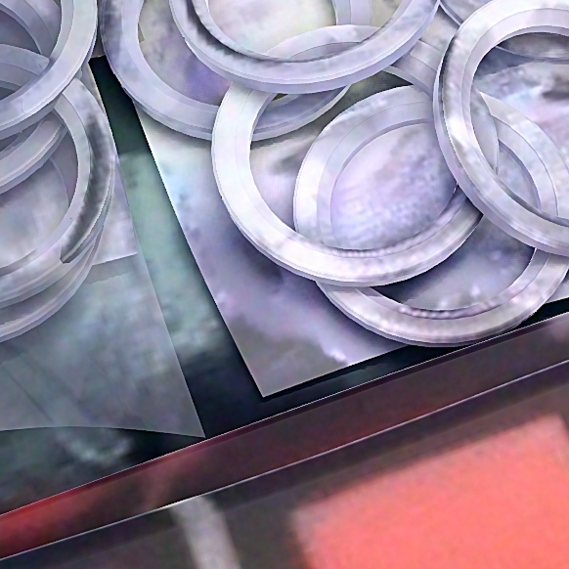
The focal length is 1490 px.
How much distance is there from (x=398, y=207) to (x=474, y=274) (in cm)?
3.1

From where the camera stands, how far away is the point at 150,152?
46.9cm

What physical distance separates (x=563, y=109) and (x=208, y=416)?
14.7cm

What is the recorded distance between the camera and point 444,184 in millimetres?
453

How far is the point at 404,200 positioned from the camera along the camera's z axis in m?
0.452

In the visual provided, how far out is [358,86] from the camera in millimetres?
467

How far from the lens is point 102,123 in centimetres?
43.7

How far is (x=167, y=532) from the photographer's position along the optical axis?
0.375m

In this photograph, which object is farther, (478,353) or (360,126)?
(360,126)

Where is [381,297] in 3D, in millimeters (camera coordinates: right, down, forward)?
(28, 4, 435)

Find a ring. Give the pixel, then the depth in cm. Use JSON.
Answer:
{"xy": [272, 72], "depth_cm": 44.1}

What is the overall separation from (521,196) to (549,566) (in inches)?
4.91

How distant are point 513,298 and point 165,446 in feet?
0.361

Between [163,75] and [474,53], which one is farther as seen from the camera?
[163,75]

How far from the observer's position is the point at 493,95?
1.528 ft

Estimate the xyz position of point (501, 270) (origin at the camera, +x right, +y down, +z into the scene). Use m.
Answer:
(0.065, -0.004, 0.445)

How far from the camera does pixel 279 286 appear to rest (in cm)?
44.4

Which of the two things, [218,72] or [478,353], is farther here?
[218,72]
